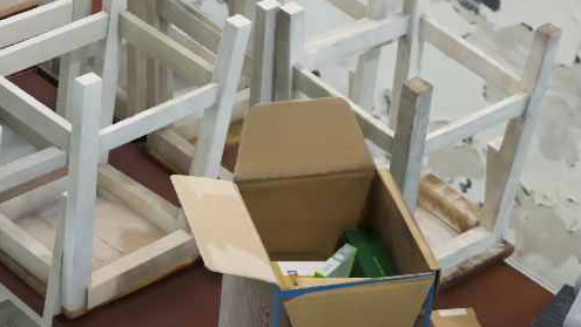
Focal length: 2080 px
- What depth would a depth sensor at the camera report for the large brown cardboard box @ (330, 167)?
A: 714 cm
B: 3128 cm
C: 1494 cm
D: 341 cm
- D: 341 cm
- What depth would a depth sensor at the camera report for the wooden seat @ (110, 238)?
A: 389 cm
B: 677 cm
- A: 389 cm
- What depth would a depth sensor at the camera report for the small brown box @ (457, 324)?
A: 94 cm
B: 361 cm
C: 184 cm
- B: 361 cm
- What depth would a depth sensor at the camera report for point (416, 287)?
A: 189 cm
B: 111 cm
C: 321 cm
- C: 321 cm
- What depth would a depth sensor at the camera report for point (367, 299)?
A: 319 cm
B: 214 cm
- A: 319 cm
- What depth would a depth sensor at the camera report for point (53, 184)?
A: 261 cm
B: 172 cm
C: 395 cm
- C: 395 cm
